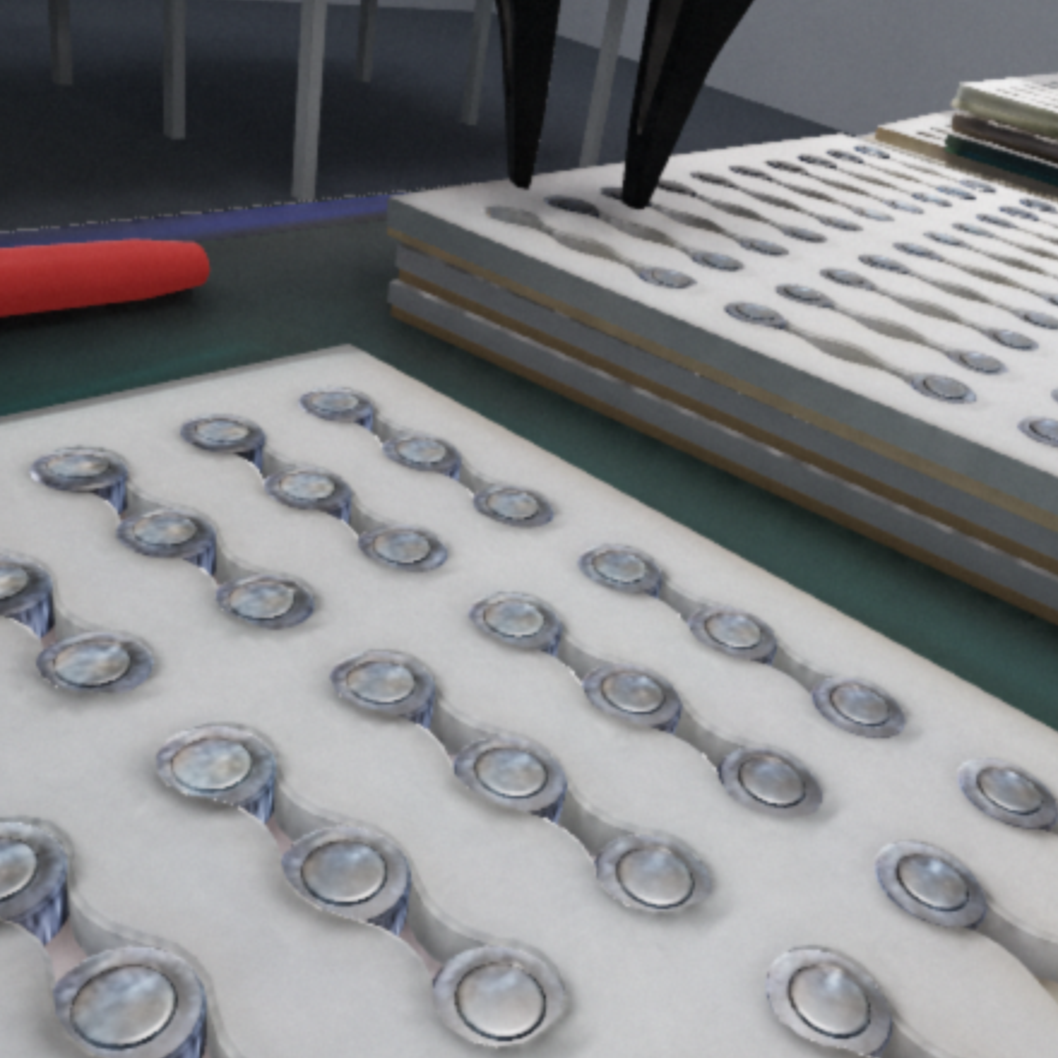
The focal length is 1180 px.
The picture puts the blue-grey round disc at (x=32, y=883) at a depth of 10.2 centimeters.
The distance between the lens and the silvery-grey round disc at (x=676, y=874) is 11.7 centimeters.
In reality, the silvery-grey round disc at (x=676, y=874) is 1.2 centimeters wide.
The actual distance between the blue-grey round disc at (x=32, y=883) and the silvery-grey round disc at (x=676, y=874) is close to 5.9 centimeters.
